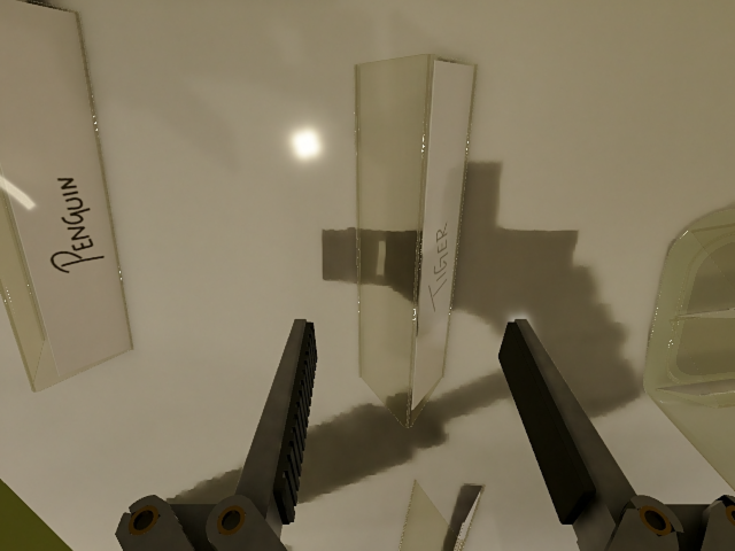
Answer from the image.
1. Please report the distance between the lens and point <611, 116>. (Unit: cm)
19.8 cm.
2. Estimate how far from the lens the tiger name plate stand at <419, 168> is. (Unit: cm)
16.4 cm.
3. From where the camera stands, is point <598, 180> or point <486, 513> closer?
Point <598, 180>.
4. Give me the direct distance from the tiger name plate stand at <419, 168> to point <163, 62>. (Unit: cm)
14.1 cm.
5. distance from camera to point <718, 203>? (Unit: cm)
21.8 cm.
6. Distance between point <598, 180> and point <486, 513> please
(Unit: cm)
30.0 cm.
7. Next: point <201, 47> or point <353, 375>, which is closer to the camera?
Point <201, 47>.
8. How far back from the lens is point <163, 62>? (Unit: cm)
18.8 cm.
